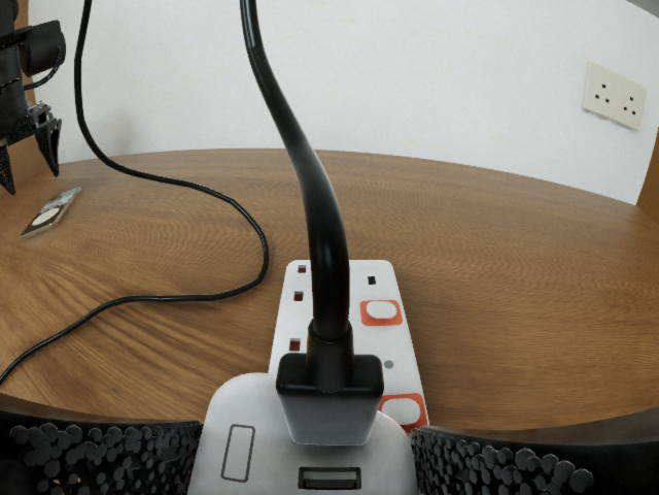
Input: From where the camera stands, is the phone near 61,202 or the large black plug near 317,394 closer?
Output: the large black plug
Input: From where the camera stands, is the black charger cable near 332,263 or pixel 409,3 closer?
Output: the black charger cable near 332,263
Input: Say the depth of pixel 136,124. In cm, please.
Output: 53.8 cm
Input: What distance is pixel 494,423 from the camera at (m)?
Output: 0.109 m
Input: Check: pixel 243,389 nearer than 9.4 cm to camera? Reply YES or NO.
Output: YES
